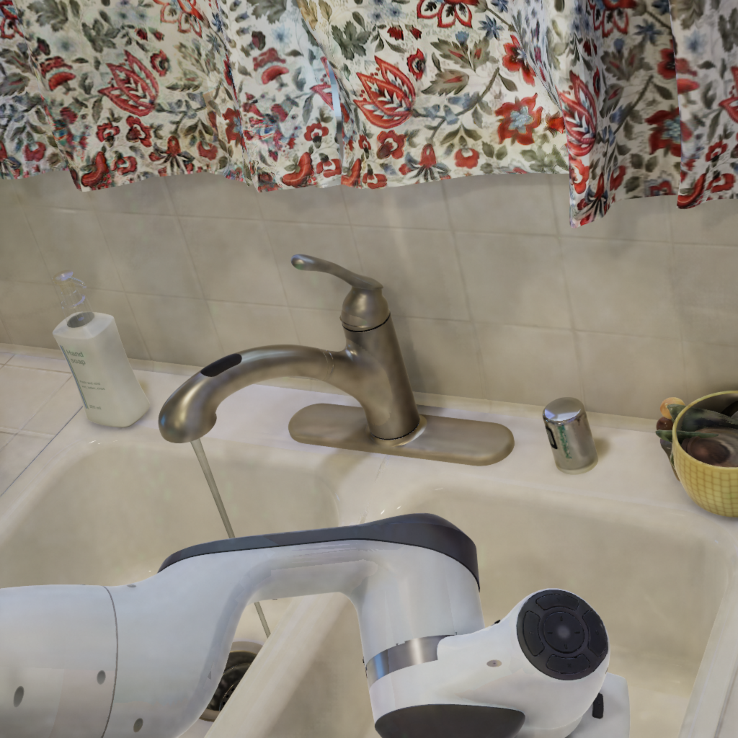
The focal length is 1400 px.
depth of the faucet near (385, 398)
1.46 metres
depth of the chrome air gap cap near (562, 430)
1.38 metres
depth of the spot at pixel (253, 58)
1.27 metres
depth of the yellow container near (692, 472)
1.29 metres
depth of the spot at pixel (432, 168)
1.28 metres
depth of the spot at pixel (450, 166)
1.28 metres
